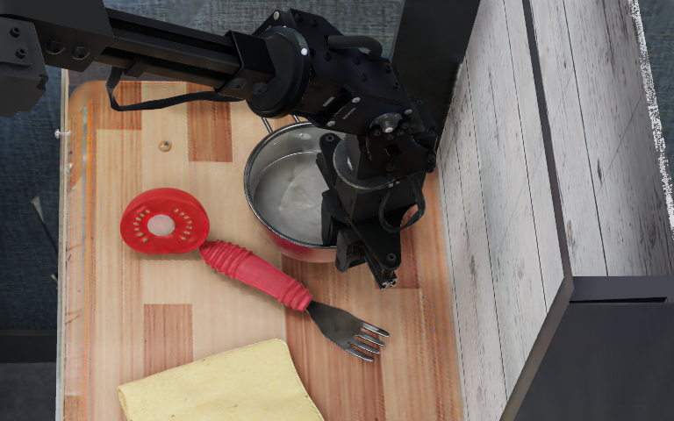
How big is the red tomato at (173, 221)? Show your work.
Actual size: about 5.7 cm
Edges: (120, 221), (208, 221)
Size in the image = 208 - 120 = 88 px
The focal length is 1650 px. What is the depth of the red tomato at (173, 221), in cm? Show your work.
Distance = focal length * actual size / size in the image = 1650 * 5.7 / 88 = 106.9 cm
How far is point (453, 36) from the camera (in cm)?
103.2
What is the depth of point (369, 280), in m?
1.095
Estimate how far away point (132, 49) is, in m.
0.799
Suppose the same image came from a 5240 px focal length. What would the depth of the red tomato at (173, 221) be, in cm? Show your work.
Distance = focal length * actual size / size in the image = 5240 * 5.7 / 88 = 339.4 cm
